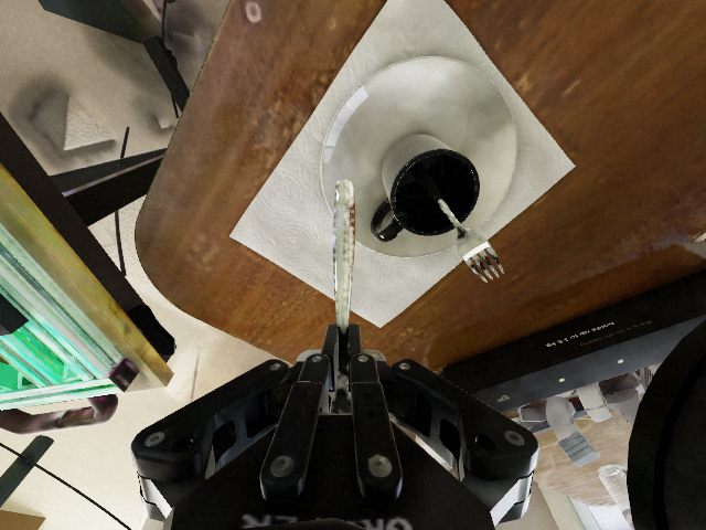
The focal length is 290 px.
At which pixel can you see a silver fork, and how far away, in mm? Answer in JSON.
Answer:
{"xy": [471, 245], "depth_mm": 275}

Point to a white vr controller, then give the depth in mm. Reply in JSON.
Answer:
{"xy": [569, 437], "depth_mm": 523}

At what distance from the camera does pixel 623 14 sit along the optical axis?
0.918 feet

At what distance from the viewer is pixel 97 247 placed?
0.452m

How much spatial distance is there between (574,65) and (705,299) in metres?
0.391

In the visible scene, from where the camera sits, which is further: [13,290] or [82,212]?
[82,212]

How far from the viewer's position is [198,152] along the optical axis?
13.53 inches

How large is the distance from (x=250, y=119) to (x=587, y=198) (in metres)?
0.433

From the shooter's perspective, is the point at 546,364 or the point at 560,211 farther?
the point at 546,364

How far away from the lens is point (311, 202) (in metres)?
0.376

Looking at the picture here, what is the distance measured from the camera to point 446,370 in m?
0.550

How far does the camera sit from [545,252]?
1.385 ft

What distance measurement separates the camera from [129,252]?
1308 mm

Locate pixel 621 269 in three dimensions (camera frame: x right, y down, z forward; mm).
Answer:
(410, 8, 440)

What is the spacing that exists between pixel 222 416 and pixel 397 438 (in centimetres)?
6.4

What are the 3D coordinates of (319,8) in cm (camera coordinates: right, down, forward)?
(-3.2, -24.5, 27.5)

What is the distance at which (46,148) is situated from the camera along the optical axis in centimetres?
107.1

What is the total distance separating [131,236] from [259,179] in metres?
1.247
